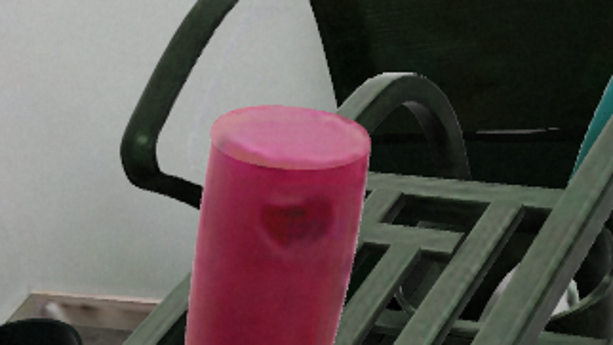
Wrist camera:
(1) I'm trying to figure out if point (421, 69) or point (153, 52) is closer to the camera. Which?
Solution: point (421, 69)
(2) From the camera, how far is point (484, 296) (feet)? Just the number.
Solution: 1.5
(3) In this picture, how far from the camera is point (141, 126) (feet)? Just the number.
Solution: 3.9
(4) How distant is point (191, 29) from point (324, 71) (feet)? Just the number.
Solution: 1.2
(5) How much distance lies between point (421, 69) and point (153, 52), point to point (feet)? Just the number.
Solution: 1.6
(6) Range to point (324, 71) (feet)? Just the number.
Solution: 5.3
